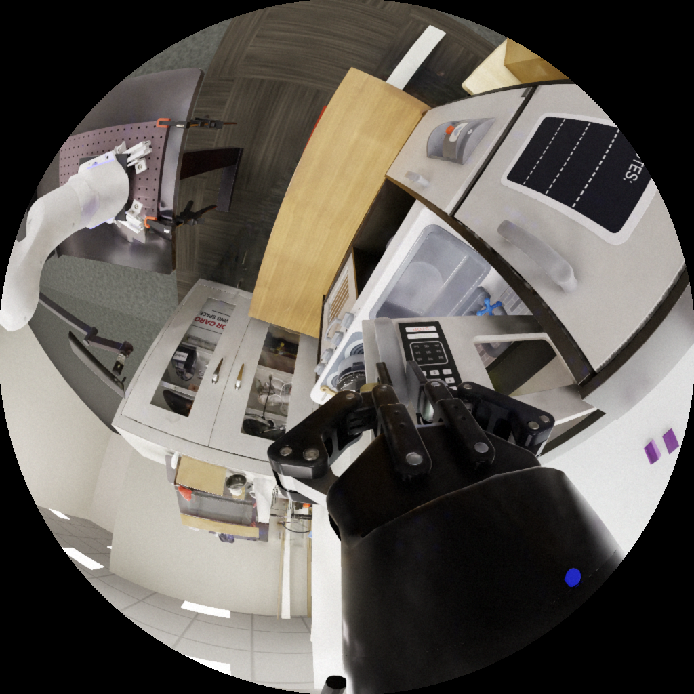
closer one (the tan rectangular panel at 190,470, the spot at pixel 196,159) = spot at pixel 196,159
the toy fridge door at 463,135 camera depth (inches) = 9.4
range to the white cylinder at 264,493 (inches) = 32.1
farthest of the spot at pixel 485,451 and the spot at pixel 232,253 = spot at pixel 232,253
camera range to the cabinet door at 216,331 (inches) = 45.8
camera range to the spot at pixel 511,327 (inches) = 9.4
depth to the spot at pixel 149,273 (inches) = 49.8
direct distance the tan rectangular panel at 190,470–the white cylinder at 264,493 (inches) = 12.3
